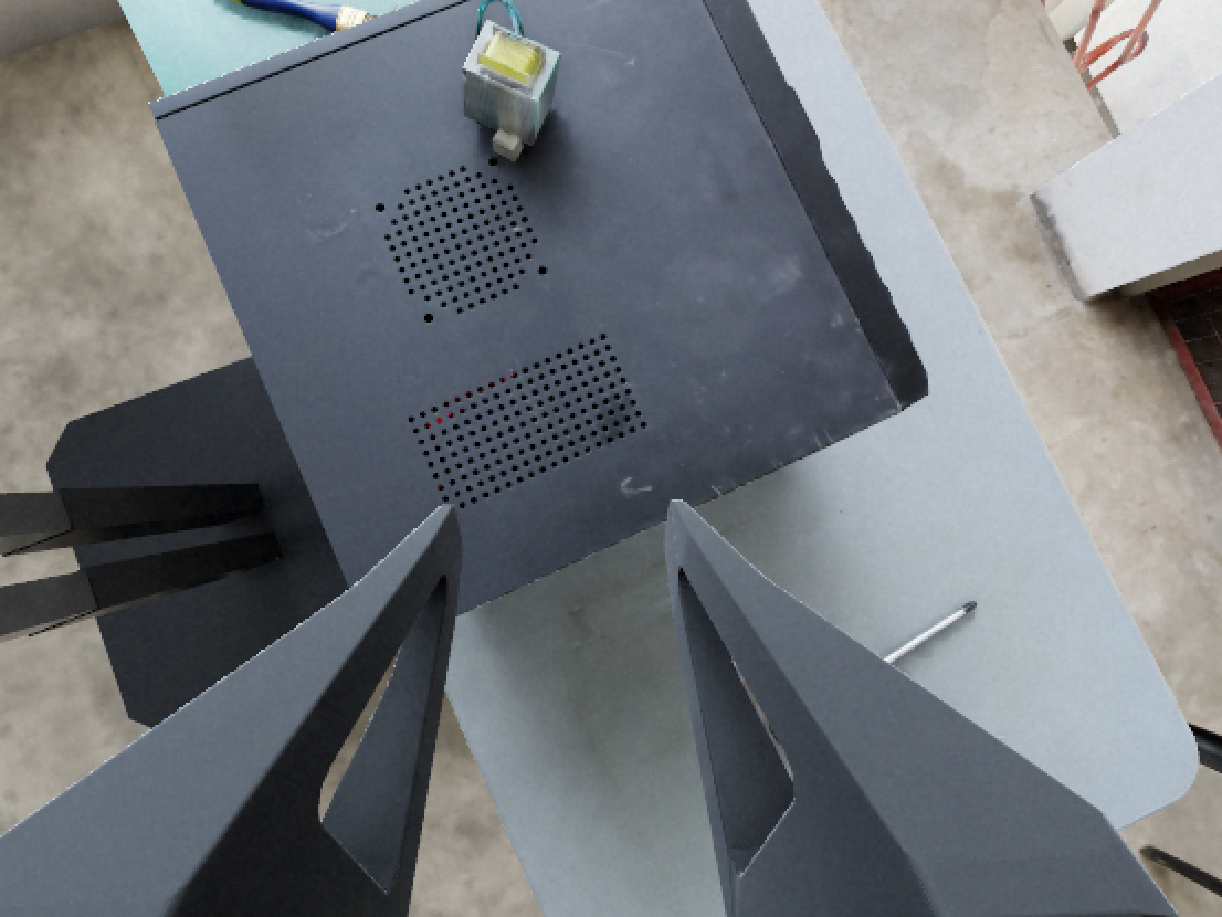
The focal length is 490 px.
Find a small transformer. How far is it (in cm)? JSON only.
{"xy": [502, 100], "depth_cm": 26.3}
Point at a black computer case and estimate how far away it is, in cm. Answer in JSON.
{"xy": [387, 356], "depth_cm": 27.8}
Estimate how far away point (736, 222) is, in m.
0.291
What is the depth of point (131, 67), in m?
1.193
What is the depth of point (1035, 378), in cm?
121.4
